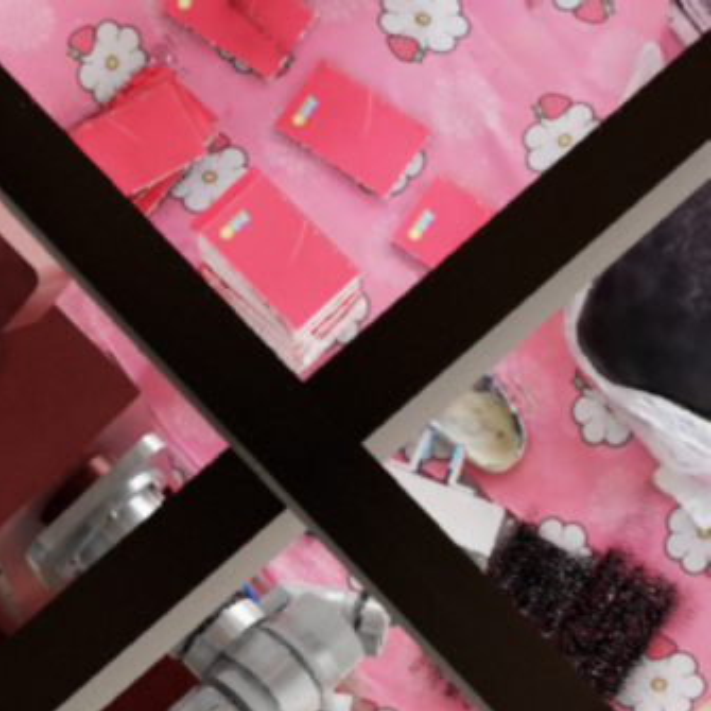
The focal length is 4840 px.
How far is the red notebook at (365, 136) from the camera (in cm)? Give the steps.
True size ≈ 12.9 cm
Endpoints: (297, 91), (409, 165)
Size in the image = √((409 − 297)² + (165 − 91)²) = 134 px
Depth = focal length × true size ÷ size in the image = 4840 × 12.9 ÷ 134 = 465.9 cm
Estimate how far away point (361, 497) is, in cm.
272.8
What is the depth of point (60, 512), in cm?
395.3
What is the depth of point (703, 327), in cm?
440.2
